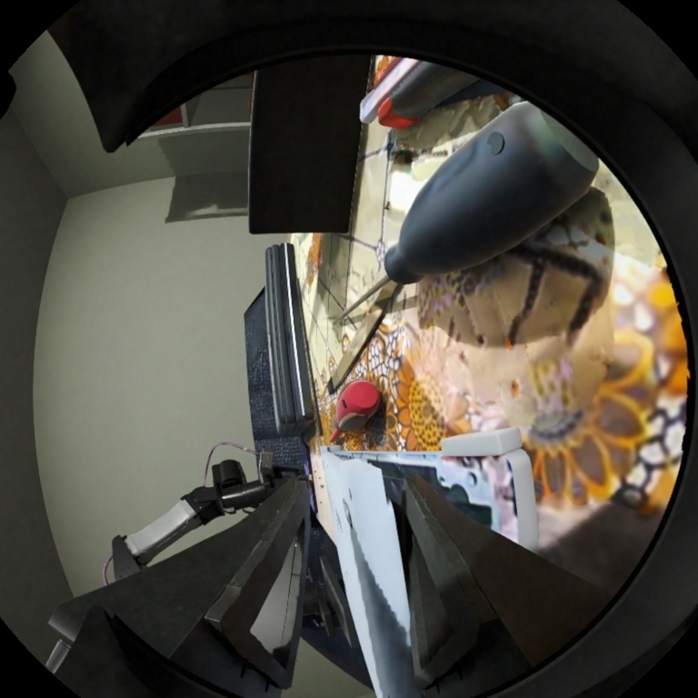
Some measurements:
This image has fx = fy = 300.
Q1. What's the camera's distance to the grey laptop back cover at [375, 565] (centimeters)?
A1. Roughly 7.0 centimetres

Q2. Which is at a greater distance from the camera, the spot at pixel [186, 469] or the closed black laptop at [274, 331]?
A2. The spot at pixel [186, 469]

Q3. What's the distance from my viewpoint to the long flat strip at [377, 308] (centimeters)?
A3. Roughly 19.5 centimetres

Q4. What is the Euclidean distance between the closed black laptop at [274, 331] and the red screwdriver at [364, 403] (centimeters)?
A4. Roughly 39.0 centimetres

Q5. Please report the distance between the lens and the red screwdriver at [364, 403]. Answer in centimeters.
A5. Roughly 19.1 centimetres

Q6. Which object, the long screwdriver at [468, 202] or the spot at pixel [301, 38], has more distance to the camera?
A6. The long screwdriver at [468, 202]

